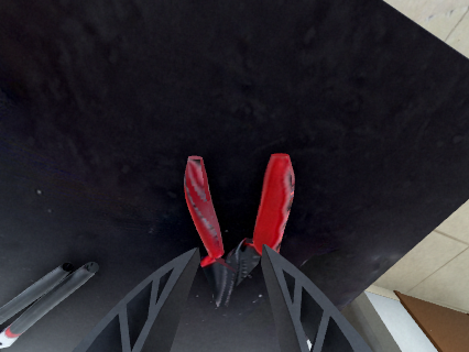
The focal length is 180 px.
To grasp the red handled wire stripper near (194,179), the jaws have to slide left.
The approach depth from the fingertips to the red handled wire stripper near (194,179) is about 2.0 centimetres.
The alignment correction needed for the spot at pixel (9,308) in the gripper's frame is 19.6 centimetres to the left and 9.1 centimetres down.
Ignoring sideways offset, the spot at pixel (231,265) is ahead of the fingertips along the gripper's pointing direction by 2.4 centimetres.
Seen from the camera, the spot at pixel (3,319) lies at a depth of 16.6 centimetres.
To center on the spot at pixel (3,319), the arm must translate left.
To be level with the spot at pixel (9,308), the gripper must still advance 2.1 centimetres.
